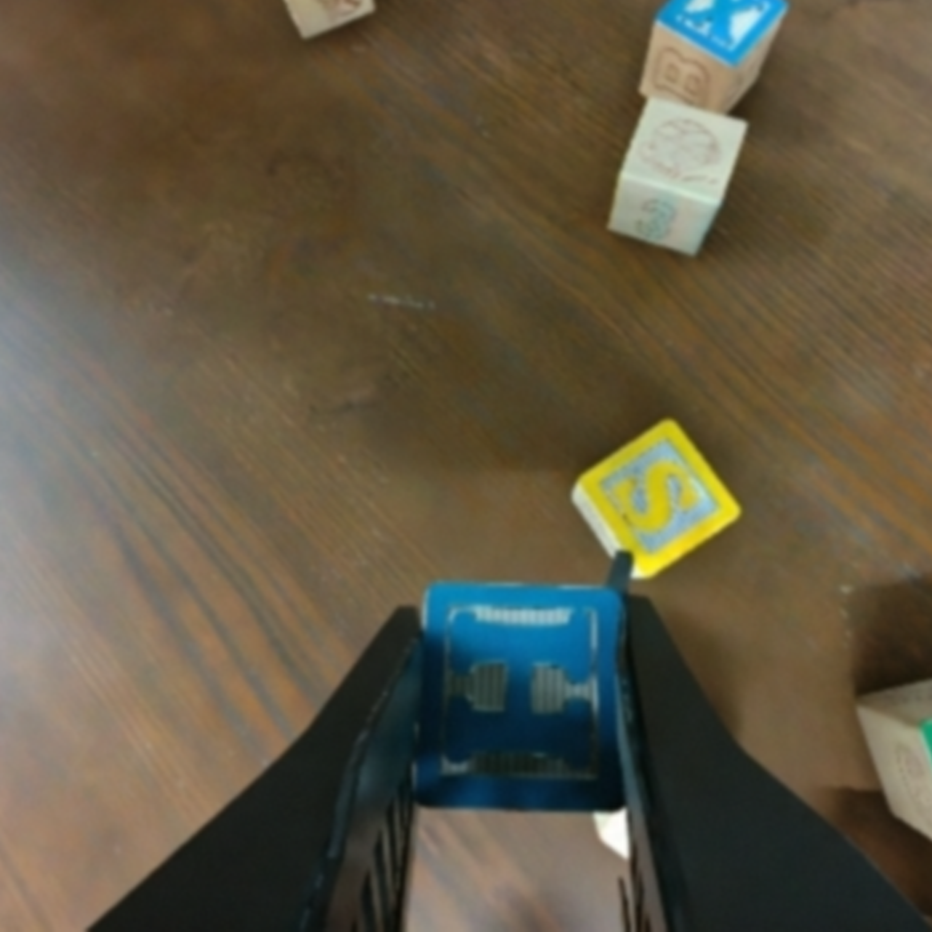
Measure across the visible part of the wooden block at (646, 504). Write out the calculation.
Real size ~ 3.6 cm
Endpoints: (599, 537), (708, 463)
Size in the image = sqrt((708 - 599)**2 + (537 - 463)**2) = 132 px
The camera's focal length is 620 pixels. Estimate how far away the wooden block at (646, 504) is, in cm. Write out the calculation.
Depth = focal length * real size / size in the image = 620 * 3.6 / 132 = 16.9 cm
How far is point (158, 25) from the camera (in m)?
0.24
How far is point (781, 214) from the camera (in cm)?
20.7
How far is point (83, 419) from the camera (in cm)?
20.3
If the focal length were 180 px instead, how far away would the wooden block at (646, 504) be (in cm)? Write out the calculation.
Depth = focal length * real size / size in the image = 180 * 3.6 / 132 = 4.9 cm
